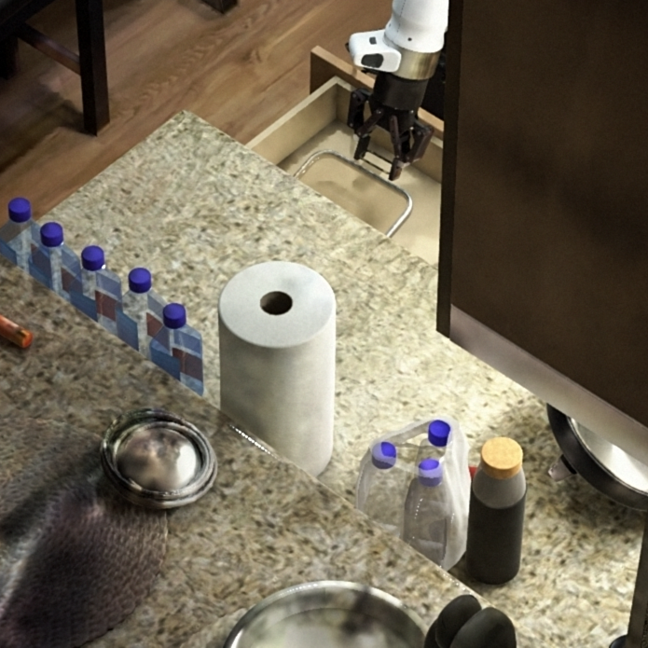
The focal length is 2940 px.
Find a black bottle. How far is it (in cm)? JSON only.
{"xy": [489, 513], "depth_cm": 365.8}
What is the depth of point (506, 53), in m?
2.90
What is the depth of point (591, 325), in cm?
306.6
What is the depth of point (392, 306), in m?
4.09
